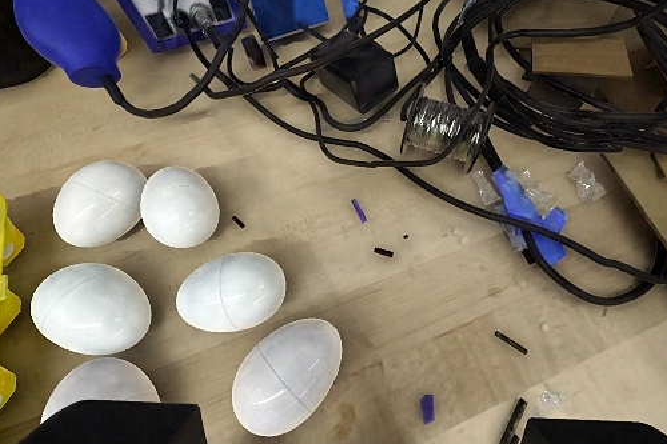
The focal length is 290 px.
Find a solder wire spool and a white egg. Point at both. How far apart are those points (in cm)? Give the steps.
Solder wire spool: pixel (440, 130), depth: about 20.8 cm
White egg: pixel (103, 206), depth: about 18.4 cm
Offset in the image plane: about 22.6 cm
Depth offset = 20.8 - 18.4 = 2.4 cm
Straight-line distance = sqrt(offset in the image plane^2 + depth offset^2) = sqrt(22.6^2 + 2.4^2) = 22.7 cm
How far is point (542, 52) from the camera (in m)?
0.25
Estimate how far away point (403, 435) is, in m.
0.16
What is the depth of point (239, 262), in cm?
16.3
